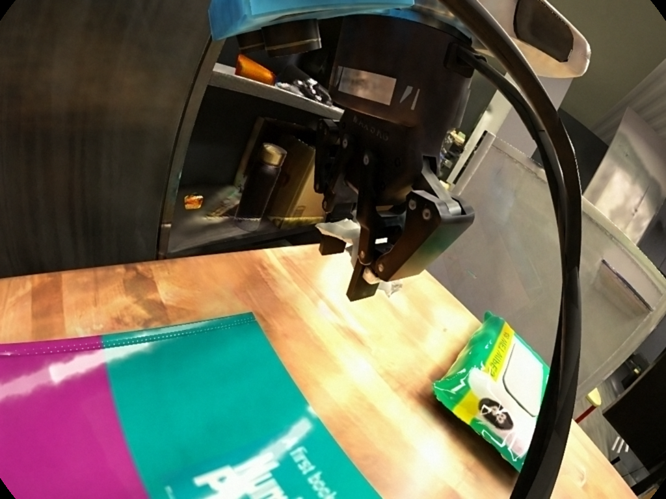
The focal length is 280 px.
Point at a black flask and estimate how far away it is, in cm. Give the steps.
Position in the image: (256, 194)
Endpoints: (246, 182), (271, 192)
Apparent span = √((271 − 246)² + (192 − 182)²) = 27 px
Real span ≈ 6.8 cm
Distance from the camera = focal length × real span ÷ apparent span = 280 × 6.8 ÷ 27 = 70.5 cm
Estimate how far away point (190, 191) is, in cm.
74.5
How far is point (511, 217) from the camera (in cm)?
100.3
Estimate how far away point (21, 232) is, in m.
0.23
